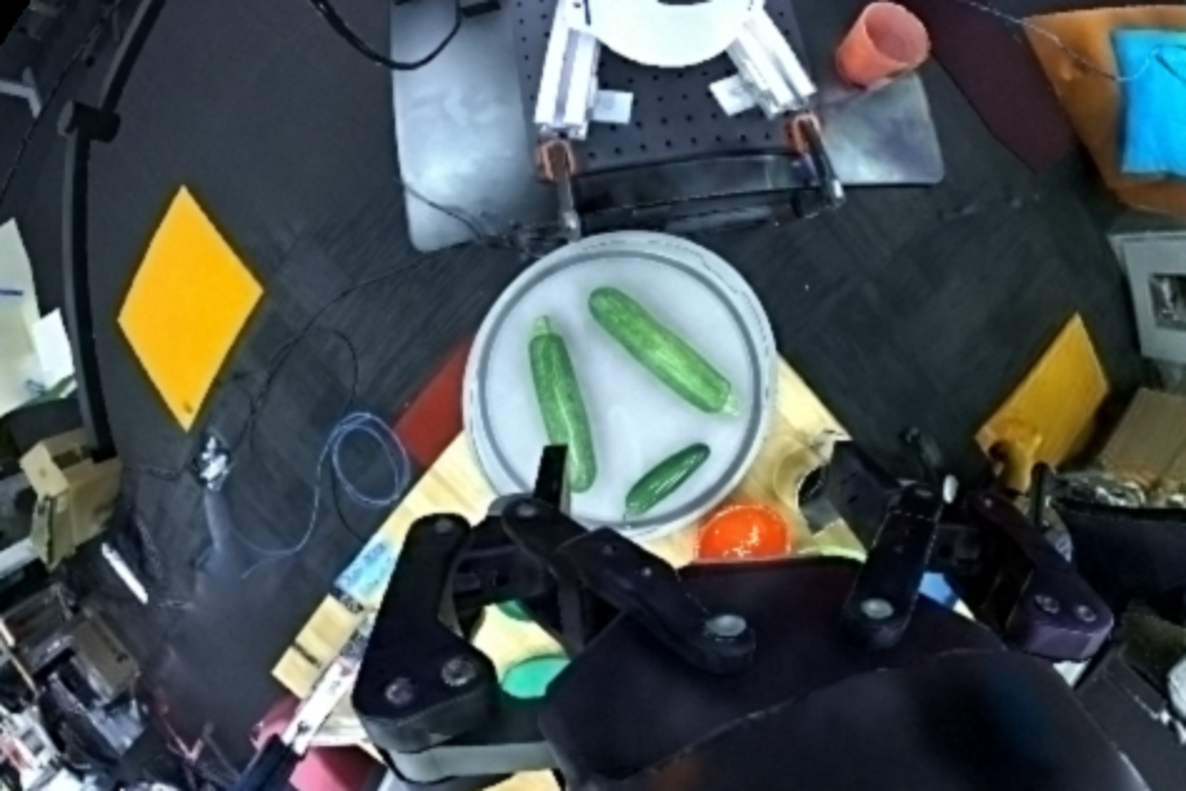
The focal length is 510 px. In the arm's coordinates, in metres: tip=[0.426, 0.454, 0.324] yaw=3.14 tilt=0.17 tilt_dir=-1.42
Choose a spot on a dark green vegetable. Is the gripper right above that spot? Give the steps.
Dark green vegetable: at (689, 461)
Going straight down, the gripper lands at: (651, 361)
Offset right in the picture ≈ 0.040 m
Offset up in the picture ≈ -0.108 m
Picture right, in the arm's axes = (cos(yaw), sin(yaw)) = (cos(3.14), sin(3.14)) = (-1.000, 0.002)
Picture up, in the arm's axes = (-sin(yaw), cos(yaw)) = (-0.002, -1.000)
Move = offset right × picture right + offset up × picture up = 0.040 × (-1.000, 0.002) + (-0.108) × (-0.002, -1.000) = (-0.040, 0.108) m
Target = tip + move = (0.426, 0.454) + (-0.040, 0.108) = (0.386, 0.562) m
Length of the move = √((-0.040)² + 0.108²) = 0.115 m
Lined up (within 0.02 m)? 0.115 ≥ 0.02, so no
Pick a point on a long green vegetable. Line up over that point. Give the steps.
Long green vegetable: at (551, 359)
Going straight down, the gripper lands at: (651, 361)
Offset right in the picture ≈ -0.098 m
Offset up in the picture ≈ 0.005 m
Picture right, in the arm's axes = (cos(yaw), sin(yaw)) = (cos(3.14), sin(3.14)) = (-1.000, 0.002)
Picture up, in the arm's axes = (-sin(yaw), cos(yaw)) = (-0.002, -1.000)
Move = offset right × picture right + offset up × picture up = -0.098 × (-1.000, 0.002) + 0.005 × (-0.002, -1.000) = (0.098, -0.005) m
Target = tip + move = (0.426, 0.454) + (0.098, -0.005) = (0.524, 0.449) m
Length of the move = √(0.098² + (-0.005)²) = 0.098 m
Lined up before moving (within 0.02 m)? 0.098 ≥ 0.02, so no
